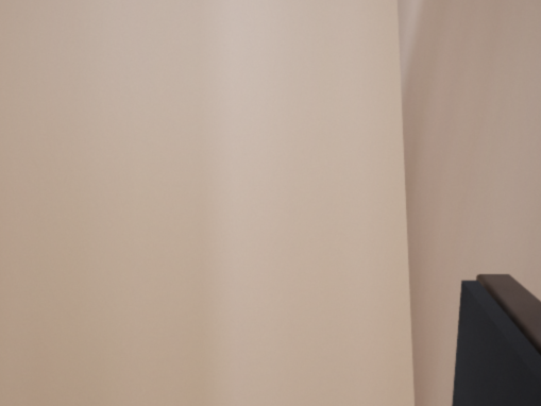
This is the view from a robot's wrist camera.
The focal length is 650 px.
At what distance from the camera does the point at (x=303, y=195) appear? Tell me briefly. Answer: Roughly 0.166 m from the viewpoint.
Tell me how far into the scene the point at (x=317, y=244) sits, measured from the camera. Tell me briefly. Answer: 0.165 m from the camera.
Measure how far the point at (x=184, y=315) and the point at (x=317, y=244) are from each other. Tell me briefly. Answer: It comes to 0.038 m.
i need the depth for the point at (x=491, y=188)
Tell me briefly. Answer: Looks like 0.181 m.
